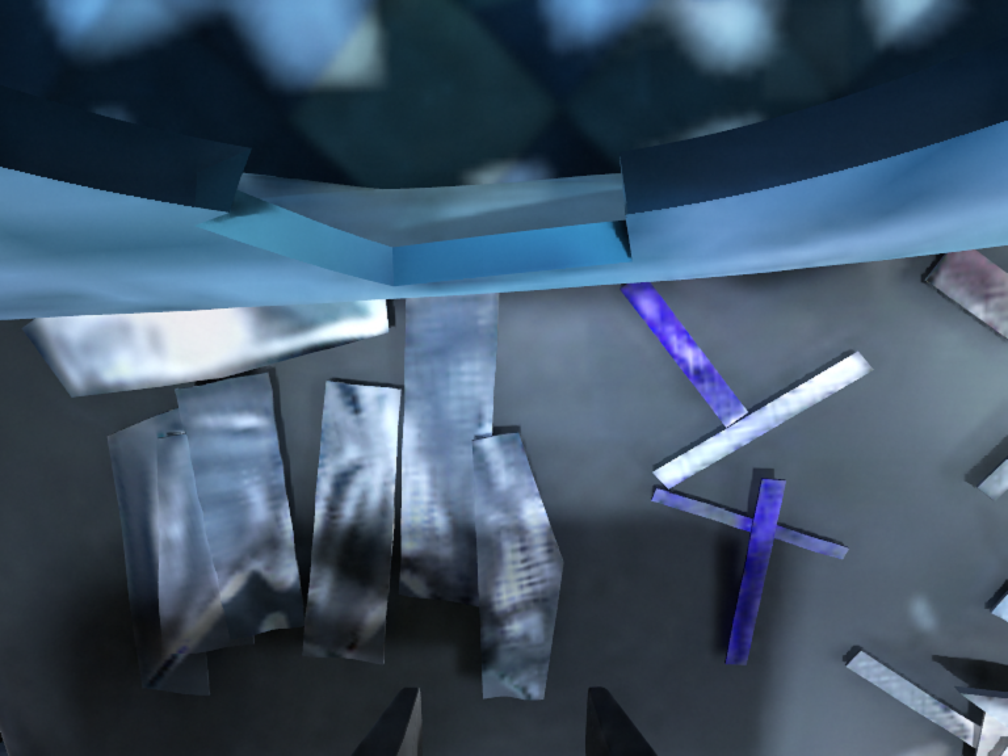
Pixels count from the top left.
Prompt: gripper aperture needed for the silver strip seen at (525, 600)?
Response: About 0.6 in

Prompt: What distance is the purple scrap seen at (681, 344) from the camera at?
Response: About 4.2 in

